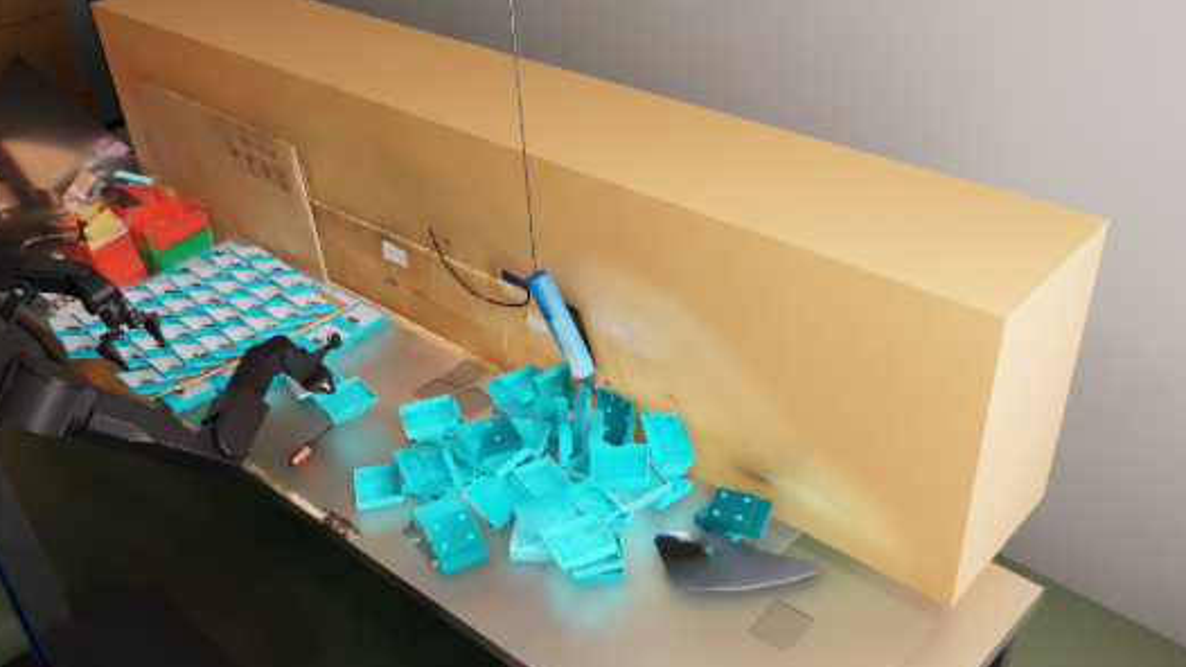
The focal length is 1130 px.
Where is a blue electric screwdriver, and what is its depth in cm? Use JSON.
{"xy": [537, 282], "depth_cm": 229.7}
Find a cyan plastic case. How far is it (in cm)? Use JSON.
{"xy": [458, 532], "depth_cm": 219.9}
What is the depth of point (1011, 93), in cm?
250.0
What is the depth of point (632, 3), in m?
3.177
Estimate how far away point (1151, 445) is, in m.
2.645
